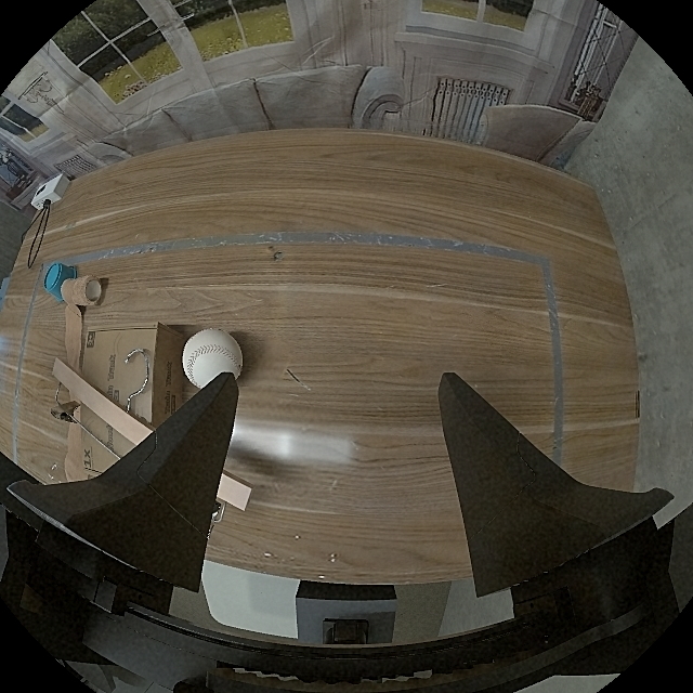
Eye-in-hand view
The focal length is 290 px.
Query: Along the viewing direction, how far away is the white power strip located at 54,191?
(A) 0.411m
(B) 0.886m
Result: A
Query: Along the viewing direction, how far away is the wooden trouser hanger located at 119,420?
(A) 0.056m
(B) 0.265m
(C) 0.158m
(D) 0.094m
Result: B
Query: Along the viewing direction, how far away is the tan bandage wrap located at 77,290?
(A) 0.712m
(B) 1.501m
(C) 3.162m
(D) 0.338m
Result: D
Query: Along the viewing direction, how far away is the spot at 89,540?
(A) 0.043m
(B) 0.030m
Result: B
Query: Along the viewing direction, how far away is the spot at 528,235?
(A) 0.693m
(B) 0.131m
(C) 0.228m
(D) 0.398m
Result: D
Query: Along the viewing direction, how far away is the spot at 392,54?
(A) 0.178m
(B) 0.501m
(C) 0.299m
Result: C
